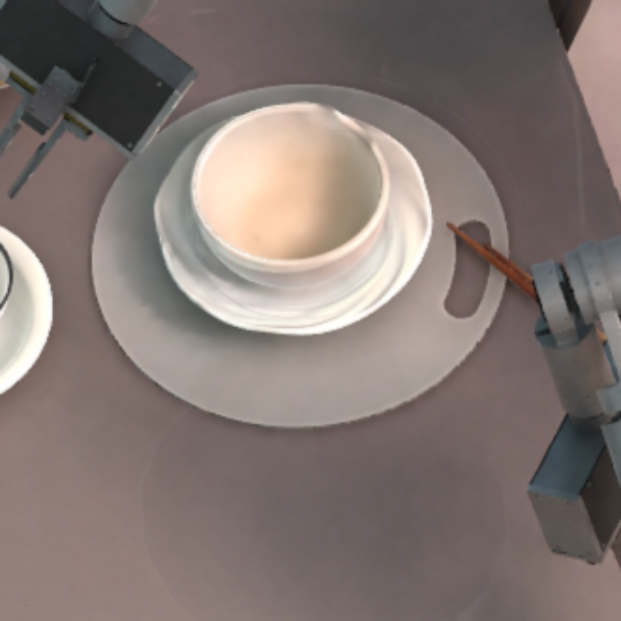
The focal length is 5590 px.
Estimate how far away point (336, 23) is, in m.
4.679
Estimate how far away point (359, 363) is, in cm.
448.8
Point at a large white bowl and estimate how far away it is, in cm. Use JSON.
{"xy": [289, 194], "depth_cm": 455.1}
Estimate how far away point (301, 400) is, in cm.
447.0
